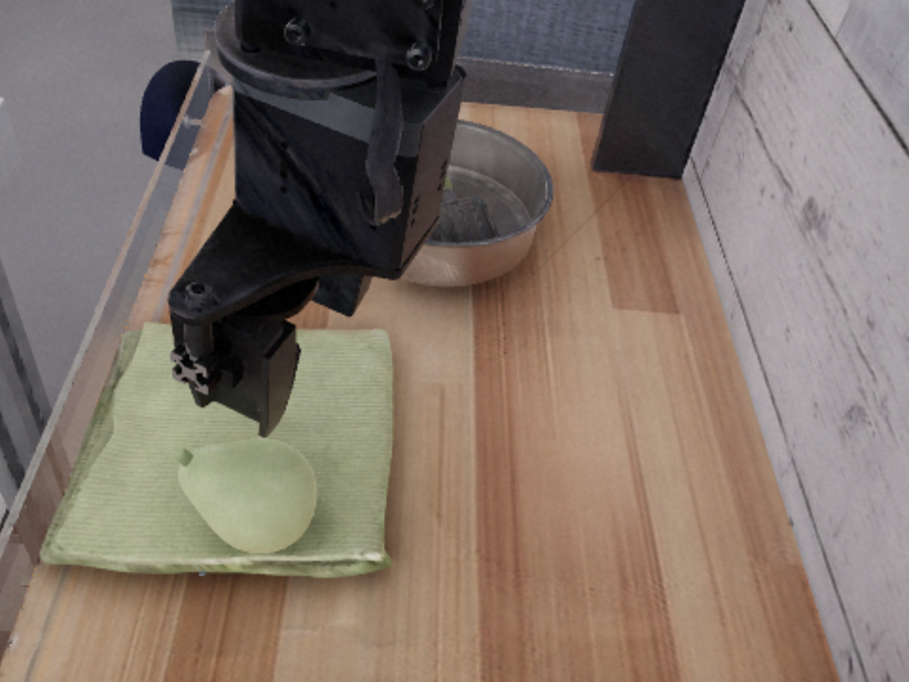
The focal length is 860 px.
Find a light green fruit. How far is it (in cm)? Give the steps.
Pixel: (243, 499)
Opposite edges: (193, 504), (315, 488)
Size in pixels = √((315 - 193)² + (504 - 488)²) = 123 px
Physical size ≈ 3.6 cm
Distance = focal length × physical size / size in pixels = 860 × 3.6 / 123 = 25.2 cm
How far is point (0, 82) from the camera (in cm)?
147.5
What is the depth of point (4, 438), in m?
0.62
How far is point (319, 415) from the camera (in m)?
0.31
